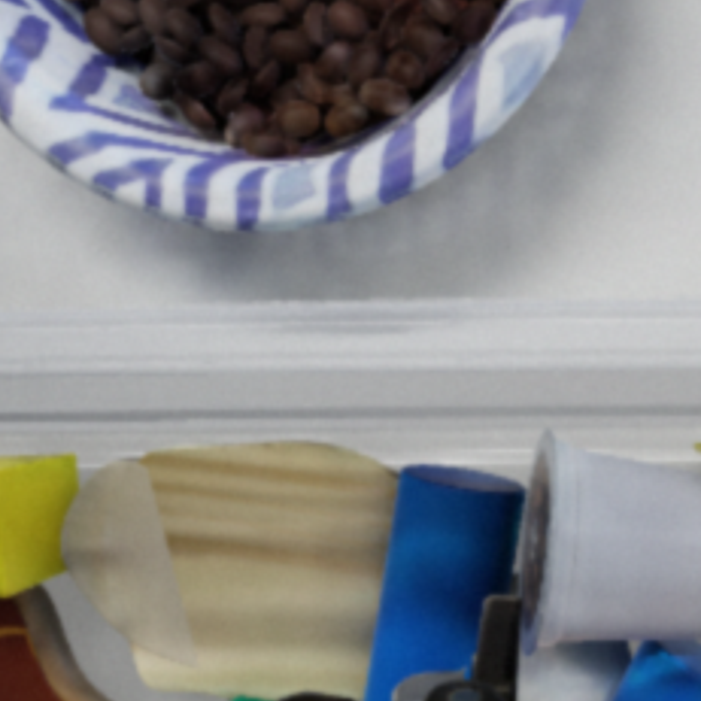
- Depth to the small blue block located at (693, 693), please. I need it in centimetres. Tell me briefly.
- About 16.2 centimeters.
- i need the depth for the point at (113, 210)
I need it in centimetres. Tell me briefly.
- Close to 23.2 centimeters.
- Which sits in front relative to the camera, the white coffee pod located at (626, 565) or the yellow arch block located at (22, 511)? Answer in a sentence.
- The white coffee pod is the nearer one.
- how far the yellow arch block located at (22, 511) from the small blue block located at (693, 693)
I need it in centimetres. Answer in a sentence.
- They're about 15.9 centimeters apart.
